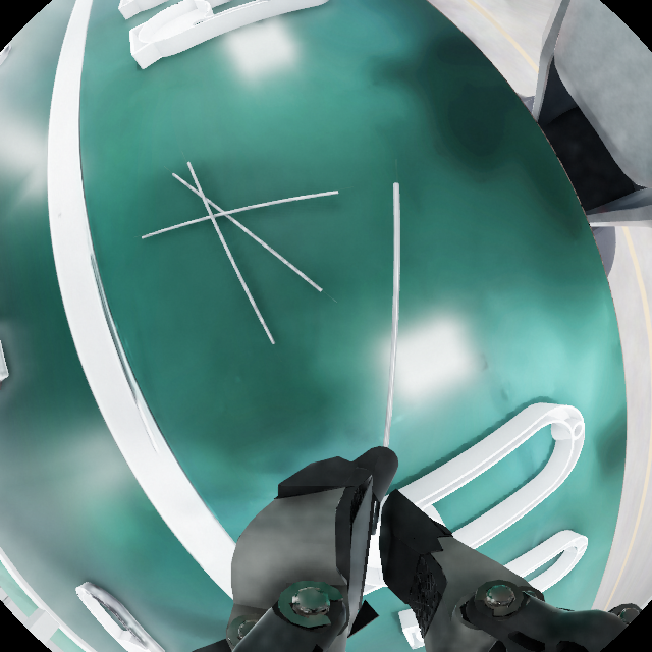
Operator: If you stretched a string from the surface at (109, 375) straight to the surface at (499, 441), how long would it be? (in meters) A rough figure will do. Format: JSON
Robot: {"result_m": 0.22}
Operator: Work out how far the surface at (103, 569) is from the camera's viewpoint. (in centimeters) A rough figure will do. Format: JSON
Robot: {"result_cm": 15}
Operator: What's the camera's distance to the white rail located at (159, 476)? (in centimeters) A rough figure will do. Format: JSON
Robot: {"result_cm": 14}
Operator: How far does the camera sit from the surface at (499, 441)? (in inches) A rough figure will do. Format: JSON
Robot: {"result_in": 5}
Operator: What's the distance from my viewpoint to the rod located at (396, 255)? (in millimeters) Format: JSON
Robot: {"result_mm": 70}
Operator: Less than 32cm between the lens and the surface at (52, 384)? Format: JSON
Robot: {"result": true}
